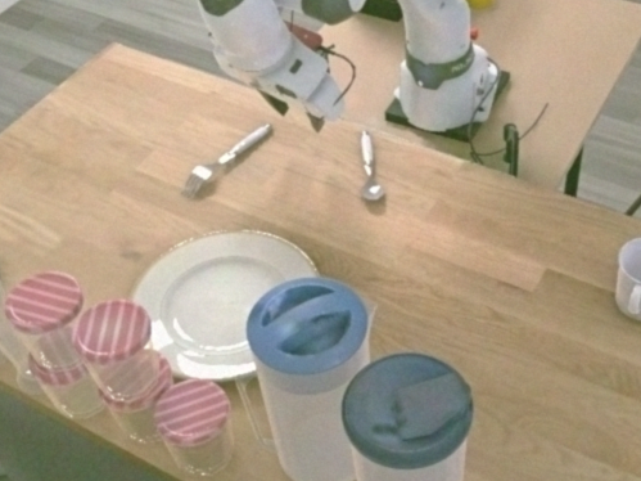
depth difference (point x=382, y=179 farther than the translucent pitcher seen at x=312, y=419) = 0.47 m.
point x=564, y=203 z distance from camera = 1.41 m.
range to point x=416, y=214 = 1.42 m.
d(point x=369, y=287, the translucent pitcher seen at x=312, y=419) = 0.35 m.
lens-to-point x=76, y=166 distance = 1.56 m.
